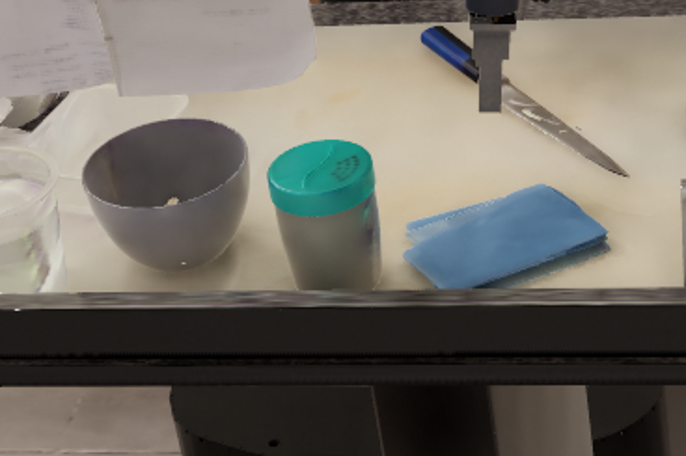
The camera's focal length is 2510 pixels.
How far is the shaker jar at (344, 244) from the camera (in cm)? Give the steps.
Actual size ≈ 7.8 cm
Opposite edges: (285, 253), (380, 239)
Size in pixels = √((380 − 285)² + (253 − 239)²) = 96 px
Distance = focal length × actual size / size in pixels = 2510 × 7.8 / 96 = 203.9 cm
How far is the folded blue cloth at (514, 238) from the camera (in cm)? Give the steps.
Actual size ≈ 15.5 cm
Opposite edges: (415, 267), (590, 216)
Size in pixels = √((590 − 415)² + (267 − 216)²) = 182 px
Distance = focal length × actual size / size in pixels = 2510 × 15.5 / 182 = 213.8 cm
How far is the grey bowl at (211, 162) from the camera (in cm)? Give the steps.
Actual size ≈ 13.7 cm
Opposite edges: (85, 194), (249, 194)
Size in pixels = 249 − 85 = 164 px
Distance = focal length × actual size / size in pixels = 2510 × 13.7 / 164 = 209.7 cm
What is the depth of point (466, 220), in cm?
213.0
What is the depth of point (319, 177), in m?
2.018
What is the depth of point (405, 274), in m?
2.092
